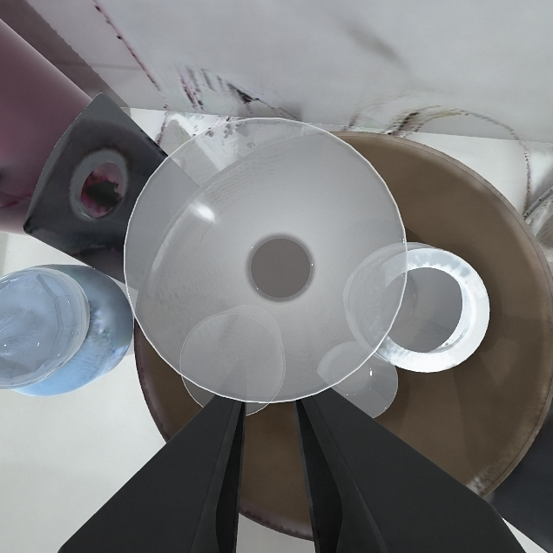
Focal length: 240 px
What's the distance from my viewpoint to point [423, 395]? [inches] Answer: 6.2 in
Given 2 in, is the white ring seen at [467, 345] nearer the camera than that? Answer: no
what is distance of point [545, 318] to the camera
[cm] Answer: 10.2 cm
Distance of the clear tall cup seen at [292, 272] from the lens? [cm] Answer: 17.8 cm
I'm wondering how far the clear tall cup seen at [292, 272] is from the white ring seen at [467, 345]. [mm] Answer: 108 mm
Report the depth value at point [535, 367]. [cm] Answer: 10.6 cm
